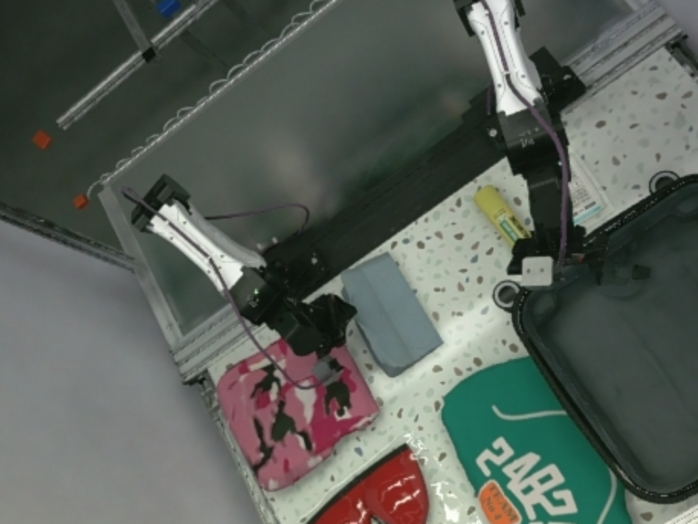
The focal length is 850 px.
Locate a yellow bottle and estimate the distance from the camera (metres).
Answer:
(513, 225), 1.583 metres

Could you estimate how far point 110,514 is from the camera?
1.294 metres

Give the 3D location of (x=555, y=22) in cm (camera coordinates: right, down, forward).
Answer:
(40.5, -47.2, 168.4)

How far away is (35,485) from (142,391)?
0.441m

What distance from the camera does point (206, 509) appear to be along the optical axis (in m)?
1.553

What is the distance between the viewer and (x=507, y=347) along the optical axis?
1.560m

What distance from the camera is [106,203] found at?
6.524 ft

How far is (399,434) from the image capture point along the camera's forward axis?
1593 millimetres

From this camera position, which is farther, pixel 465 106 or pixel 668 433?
pixel 465 106

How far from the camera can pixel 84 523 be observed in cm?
122.6

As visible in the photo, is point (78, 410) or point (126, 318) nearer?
point (78, 410)

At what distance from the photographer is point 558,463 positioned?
1.436 meters

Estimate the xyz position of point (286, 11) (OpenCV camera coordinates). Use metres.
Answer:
(-0.217, -0.865, 2.929)

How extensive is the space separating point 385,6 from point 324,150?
0.341 metres

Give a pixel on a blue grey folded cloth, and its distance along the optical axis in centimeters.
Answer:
(394, 321), 163.1 centimeters

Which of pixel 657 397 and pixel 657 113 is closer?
pixel 657 397

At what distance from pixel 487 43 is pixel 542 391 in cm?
61.6

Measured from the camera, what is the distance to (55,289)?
157.1 centimetres

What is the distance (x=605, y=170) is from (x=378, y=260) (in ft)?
1.505
